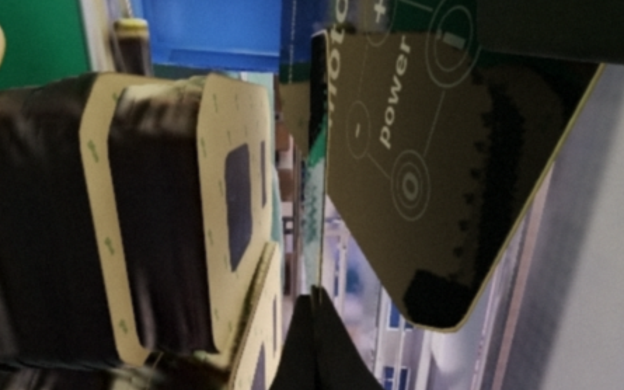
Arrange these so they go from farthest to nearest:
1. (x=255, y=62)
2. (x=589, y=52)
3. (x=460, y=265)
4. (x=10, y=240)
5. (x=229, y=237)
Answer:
1. (x=255, y=62)
2. (x=229, y=237)
3. (x=10, y=240)
4. (x=460, y=265)
5. (x=589, y=52)

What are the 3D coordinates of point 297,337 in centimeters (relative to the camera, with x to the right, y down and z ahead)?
(-0.3, 3.2, 8.4)

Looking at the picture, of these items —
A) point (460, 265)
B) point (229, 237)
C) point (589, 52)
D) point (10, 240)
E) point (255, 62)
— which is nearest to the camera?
point (589, 52)

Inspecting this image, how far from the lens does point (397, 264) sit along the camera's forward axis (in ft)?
0.307

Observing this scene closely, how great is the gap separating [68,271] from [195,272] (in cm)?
3.2

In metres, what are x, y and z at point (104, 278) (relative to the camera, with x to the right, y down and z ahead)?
(-0.054, 0.022, 0.095)

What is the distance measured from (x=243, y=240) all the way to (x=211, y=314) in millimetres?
50

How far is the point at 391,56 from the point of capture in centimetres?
9.0

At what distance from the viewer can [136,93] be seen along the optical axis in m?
0.107

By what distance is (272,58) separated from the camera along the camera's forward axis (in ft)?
1.052

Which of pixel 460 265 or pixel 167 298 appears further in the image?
pixel 167 298

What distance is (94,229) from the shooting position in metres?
0.092

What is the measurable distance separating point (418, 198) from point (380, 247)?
0.88 inches

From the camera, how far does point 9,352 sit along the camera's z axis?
0.104 meters

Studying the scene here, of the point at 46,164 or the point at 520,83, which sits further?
the point at 46,164

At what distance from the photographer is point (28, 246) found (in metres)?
0.095

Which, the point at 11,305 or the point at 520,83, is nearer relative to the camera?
the point at 520,83

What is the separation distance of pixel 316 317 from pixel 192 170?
48mm

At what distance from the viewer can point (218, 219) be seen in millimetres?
116

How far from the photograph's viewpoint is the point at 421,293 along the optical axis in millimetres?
84

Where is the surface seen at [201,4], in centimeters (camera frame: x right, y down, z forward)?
(-7.8, -12.9, 28.1)

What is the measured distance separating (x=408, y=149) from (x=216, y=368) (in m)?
0.086
